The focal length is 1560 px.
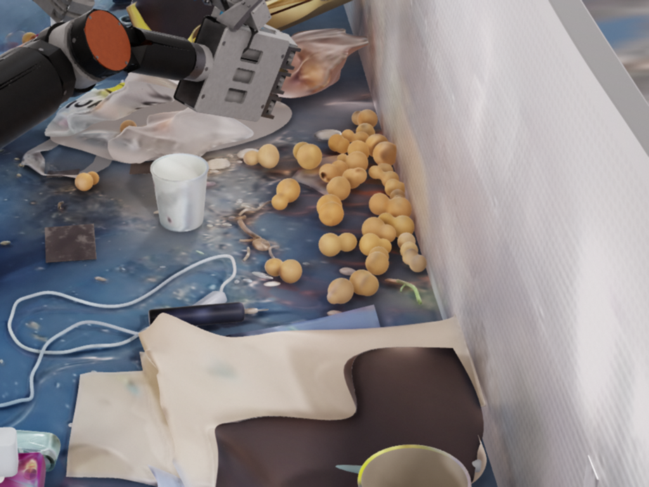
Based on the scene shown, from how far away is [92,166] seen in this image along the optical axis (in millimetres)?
2060

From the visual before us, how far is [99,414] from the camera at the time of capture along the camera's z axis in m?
1.61

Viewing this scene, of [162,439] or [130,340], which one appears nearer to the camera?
[162,439]

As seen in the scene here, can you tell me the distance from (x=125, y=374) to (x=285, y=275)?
24.7cm

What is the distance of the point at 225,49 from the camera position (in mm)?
1700

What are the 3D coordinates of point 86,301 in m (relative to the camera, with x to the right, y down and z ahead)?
(-0.272, 0.066, 1.780)

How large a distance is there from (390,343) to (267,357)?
13.2 centimetres

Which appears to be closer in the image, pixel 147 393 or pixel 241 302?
pixel 147 393

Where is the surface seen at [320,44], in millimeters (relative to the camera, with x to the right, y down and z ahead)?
(-6, -289, 2259)

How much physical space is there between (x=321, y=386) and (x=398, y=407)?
112 millimetres

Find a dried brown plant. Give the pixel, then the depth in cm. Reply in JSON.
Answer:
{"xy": [260, 244], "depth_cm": 189.3}

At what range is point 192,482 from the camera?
1501mm

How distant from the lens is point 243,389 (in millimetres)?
1614

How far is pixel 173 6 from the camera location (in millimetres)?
2399

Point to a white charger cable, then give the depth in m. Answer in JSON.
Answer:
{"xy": [222, 298], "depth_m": 1.777}

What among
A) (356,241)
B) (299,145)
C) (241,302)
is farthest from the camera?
(299,145)

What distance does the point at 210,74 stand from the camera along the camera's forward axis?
5.577 feet

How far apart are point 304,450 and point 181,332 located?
0.22 meters

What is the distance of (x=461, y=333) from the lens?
1.66m
